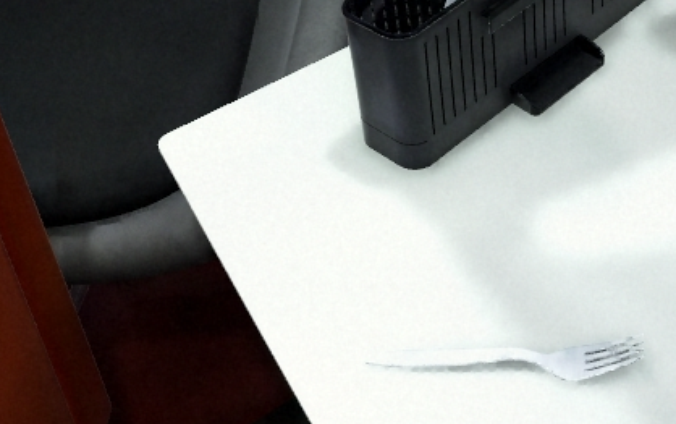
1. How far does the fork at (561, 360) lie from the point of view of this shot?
~33.6 inches
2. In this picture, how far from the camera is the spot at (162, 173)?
~52.8 inches
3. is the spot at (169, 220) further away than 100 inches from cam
No
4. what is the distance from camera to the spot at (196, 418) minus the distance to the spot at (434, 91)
~30.1 inches
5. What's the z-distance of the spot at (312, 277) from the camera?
~36.4 inches
